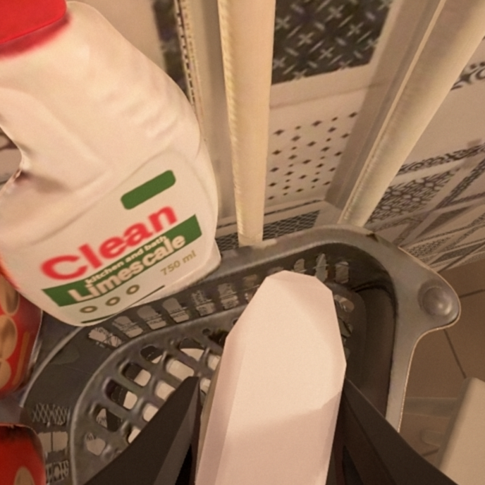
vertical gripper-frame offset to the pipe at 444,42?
Up: 3.0 in
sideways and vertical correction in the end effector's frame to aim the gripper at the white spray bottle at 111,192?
Left: 2.2 in, up: 1.1 in
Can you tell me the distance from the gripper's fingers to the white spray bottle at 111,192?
3.6 in
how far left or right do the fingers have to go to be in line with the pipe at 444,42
Right: 3.1 in
